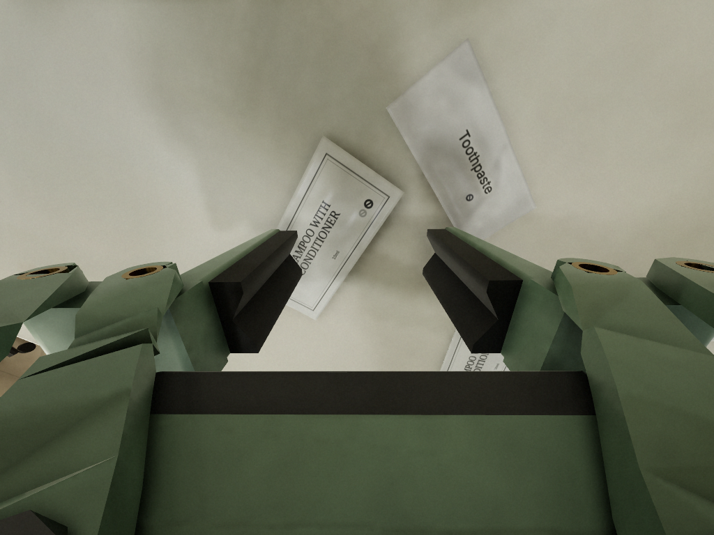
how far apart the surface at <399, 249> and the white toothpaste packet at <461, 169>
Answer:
49 millimeters
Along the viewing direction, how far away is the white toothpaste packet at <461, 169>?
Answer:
106 millimeters
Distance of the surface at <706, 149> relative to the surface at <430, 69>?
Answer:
138 millimeters
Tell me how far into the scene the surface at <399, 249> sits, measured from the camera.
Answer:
127 millimeters
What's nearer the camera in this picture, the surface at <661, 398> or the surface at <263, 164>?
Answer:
the surface at <661, 398>
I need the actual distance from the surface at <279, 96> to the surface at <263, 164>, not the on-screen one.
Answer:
30 millimeters
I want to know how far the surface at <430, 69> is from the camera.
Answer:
94 millimeters
